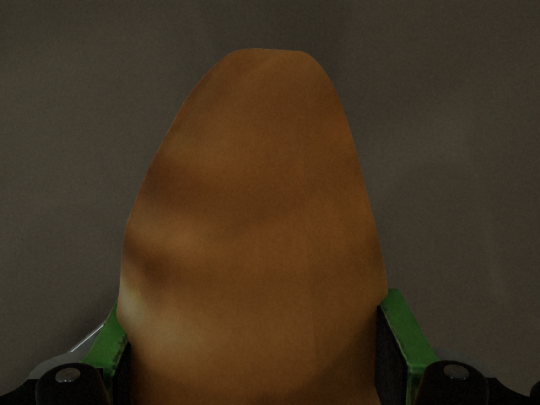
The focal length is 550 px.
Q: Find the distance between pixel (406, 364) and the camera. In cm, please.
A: 11.2 centimeters
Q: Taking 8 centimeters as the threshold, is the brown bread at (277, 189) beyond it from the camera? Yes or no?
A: Yes
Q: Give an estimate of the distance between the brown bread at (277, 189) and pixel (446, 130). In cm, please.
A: 12.7 centimeters
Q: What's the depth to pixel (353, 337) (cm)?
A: 13.3 centimeters
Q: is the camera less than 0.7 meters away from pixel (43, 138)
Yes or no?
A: Yes
